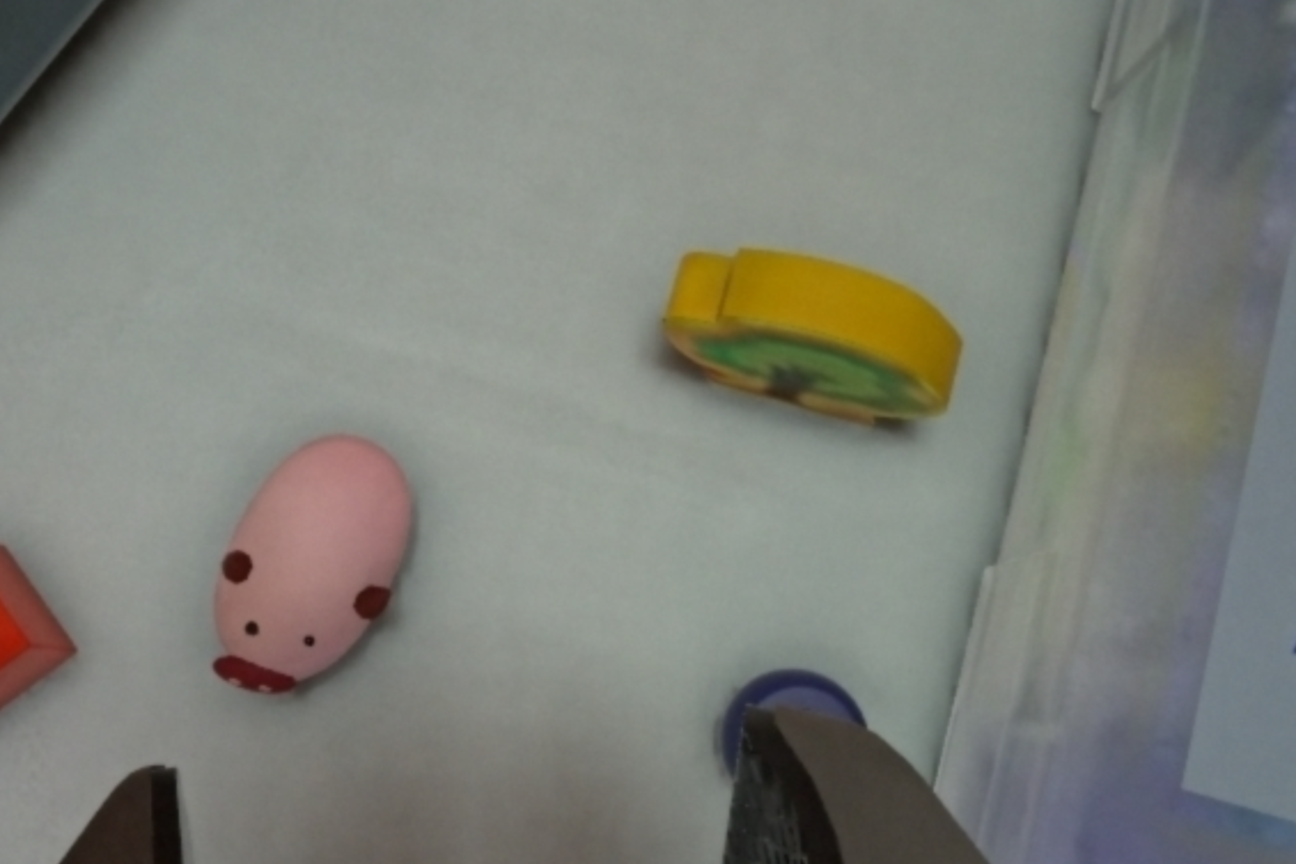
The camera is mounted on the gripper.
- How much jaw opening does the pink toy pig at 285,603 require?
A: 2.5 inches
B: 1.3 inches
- B: 1.3 inches
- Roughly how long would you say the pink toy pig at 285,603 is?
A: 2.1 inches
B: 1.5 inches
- A: 2.1 inches
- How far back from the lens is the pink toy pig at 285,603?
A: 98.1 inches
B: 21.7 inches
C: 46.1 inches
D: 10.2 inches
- D: 10.2 inches
